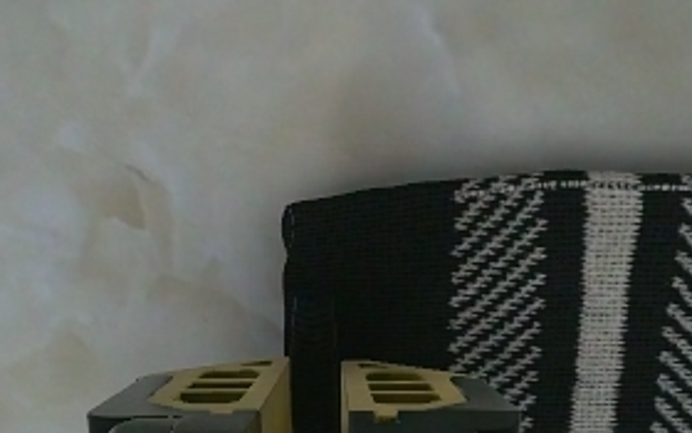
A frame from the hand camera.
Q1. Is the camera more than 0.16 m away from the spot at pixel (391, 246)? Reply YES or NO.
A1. YES

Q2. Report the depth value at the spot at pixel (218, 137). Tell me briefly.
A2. Maybe 0.207 m.

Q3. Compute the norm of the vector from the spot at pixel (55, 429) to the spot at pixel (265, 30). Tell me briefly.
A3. It's about 0.112 m.

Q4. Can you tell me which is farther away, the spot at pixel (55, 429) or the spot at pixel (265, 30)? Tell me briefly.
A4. That would be the spot at pixel (55, 429).

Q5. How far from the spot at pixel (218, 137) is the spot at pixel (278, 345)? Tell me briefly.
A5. Roughly 0.051 m.

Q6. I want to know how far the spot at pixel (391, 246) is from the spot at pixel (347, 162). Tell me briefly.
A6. Best guess: 0.021 m.

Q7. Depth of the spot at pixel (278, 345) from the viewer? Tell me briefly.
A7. About 0.224 m from the camera.

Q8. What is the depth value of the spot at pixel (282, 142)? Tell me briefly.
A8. Looks like 0.206 m.

